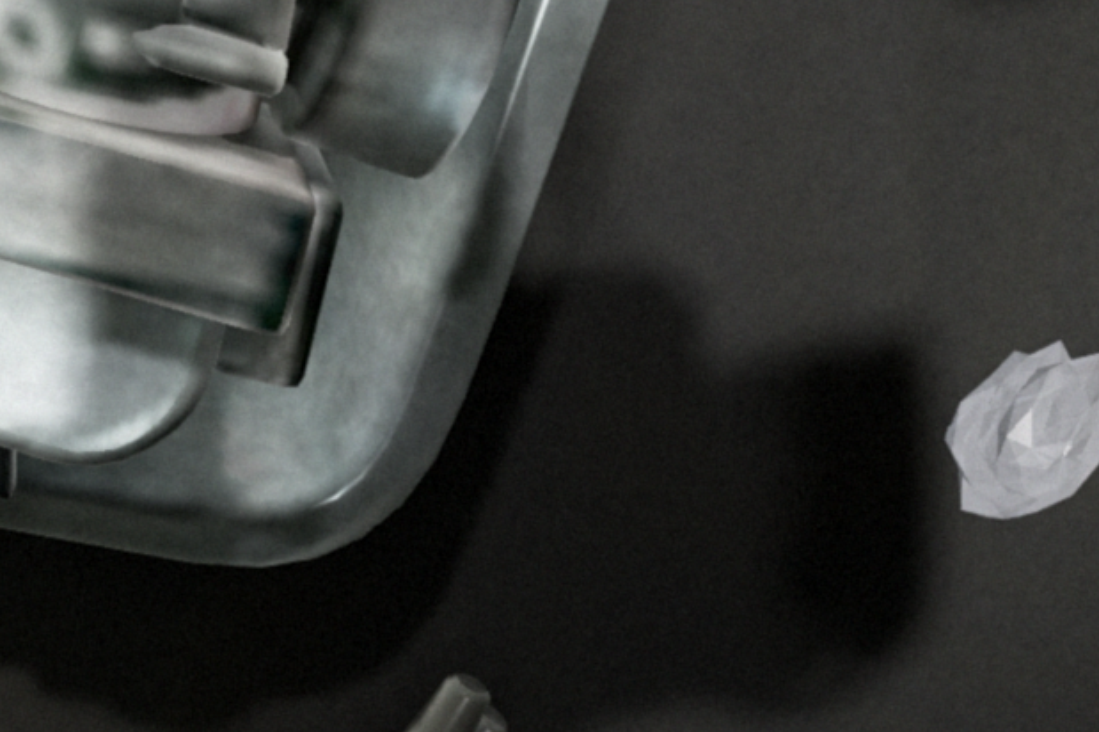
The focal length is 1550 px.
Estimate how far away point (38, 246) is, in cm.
15.4
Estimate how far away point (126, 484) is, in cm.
20.2
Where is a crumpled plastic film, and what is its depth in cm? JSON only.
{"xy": [1028, 423], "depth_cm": 25.4}
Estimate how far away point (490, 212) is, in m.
0.20
